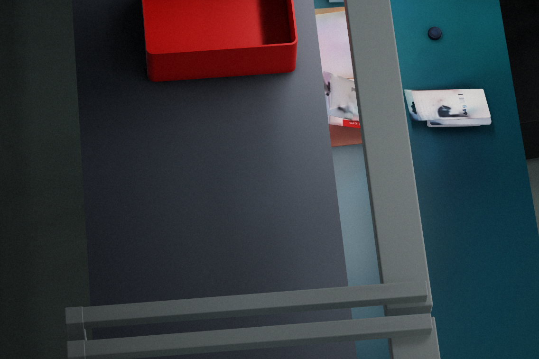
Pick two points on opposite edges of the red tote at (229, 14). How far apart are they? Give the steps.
True size ≈ 31.1 cm
Edges: (143, 21), (294, 10)
Apparent size = √((294 − 143)² + (21 − 10)²) = 151 px
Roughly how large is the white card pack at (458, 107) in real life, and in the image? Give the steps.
True size ≈ 17.6 cm
Edges: (408, 108), (488, 107)
Apparent size = √((488 − 408)² + (108 − 107)²) = 80 px
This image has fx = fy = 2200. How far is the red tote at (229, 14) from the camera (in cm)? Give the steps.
Distance = focal length × true size ÷ apparent size = 2200 × 31.1 ÷ 151 = 453.1 cm
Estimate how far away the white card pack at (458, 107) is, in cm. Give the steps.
Distance = focal length × true size ÷ apparent size = 2200 × 17.6 ÷ 80 = 484.0 cm
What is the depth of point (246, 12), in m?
4.508
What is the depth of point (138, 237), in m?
4.262
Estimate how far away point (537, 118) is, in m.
5.478
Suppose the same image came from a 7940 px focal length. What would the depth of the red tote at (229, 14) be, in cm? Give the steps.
Distance = focal length × true size ÷ apparent size = 7940 × 31.1 ÷ 151 = 1635.3 cm
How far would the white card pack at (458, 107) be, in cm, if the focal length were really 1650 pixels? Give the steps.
Distance = focal length × true size ÷ apparent size = 1650 × 17.6 ÷ 80 = 363.0 cm
